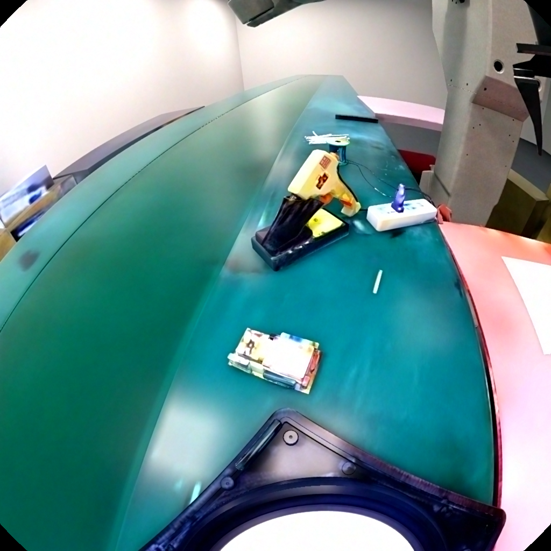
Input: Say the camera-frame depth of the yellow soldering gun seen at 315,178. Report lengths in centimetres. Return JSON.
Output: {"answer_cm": 31.8}
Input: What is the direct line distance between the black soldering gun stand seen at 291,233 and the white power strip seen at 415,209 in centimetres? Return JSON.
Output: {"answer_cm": 23.4}
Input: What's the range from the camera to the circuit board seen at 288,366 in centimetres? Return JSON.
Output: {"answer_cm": 22.8}
